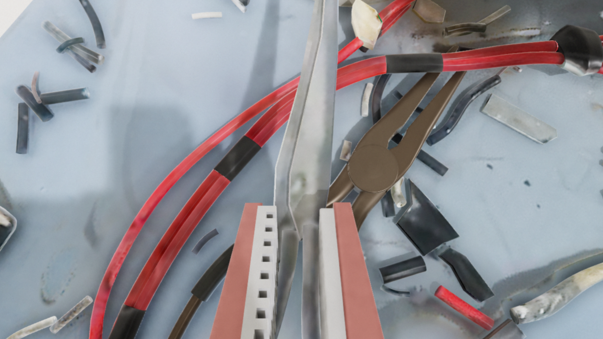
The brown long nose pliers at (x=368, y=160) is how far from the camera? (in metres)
Estimated at 0.148 m.
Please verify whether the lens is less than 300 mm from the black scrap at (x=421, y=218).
yes
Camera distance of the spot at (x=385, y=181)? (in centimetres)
Its depth is about 14.6 cm.
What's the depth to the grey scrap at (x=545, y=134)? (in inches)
Close to 6.3 in.
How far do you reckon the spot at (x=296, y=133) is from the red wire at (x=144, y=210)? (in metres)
approx 0.075 m
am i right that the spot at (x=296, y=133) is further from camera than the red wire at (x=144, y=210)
no
